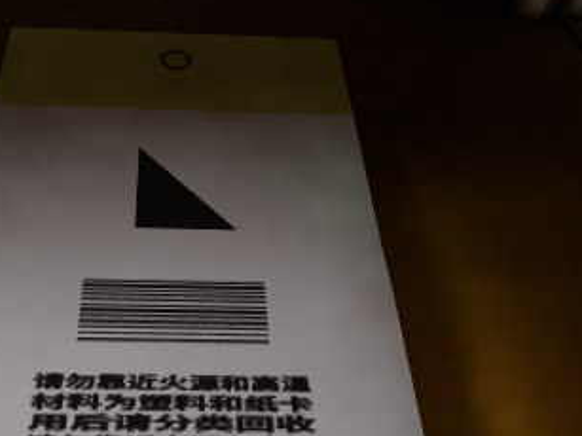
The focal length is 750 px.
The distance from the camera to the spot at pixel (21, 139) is 14 centimetres.
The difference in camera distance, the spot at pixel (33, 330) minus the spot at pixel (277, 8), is -15 centimetres.
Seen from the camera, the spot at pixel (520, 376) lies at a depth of 17 centimetres.
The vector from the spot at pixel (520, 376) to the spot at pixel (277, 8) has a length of 15 centimetres.
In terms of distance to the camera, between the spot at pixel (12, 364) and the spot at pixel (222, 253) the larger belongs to the spot at pixel (222, 253).
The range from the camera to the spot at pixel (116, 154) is 14 centimetres.
